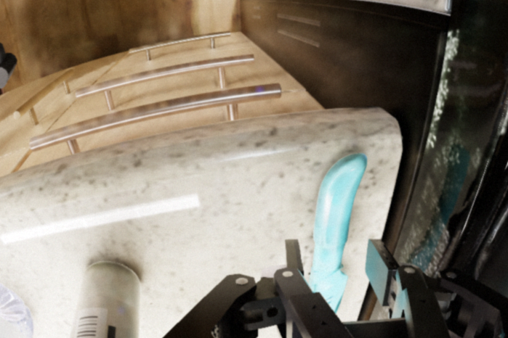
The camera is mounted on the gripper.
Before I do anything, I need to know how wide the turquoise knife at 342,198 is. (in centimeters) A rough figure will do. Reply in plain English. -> Measured across, the turquoise knife at 342,198 comes to 2 centimeters.
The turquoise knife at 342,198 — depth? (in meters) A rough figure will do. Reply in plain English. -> Seen from the camera, the turquoise knife at 342,198 lies at a depth of 0.16 meters.
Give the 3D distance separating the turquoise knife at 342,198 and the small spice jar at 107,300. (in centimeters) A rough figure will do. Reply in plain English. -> A string stretched from the turquoise knife at 342,198 to the small spice jar at 107,300 would measure 14 centimeters.
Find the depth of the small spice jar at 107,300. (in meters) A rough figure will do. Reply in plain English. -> Relative to the camera, the small spice jar at 107,300 sits at a depth of 0.14 meters.
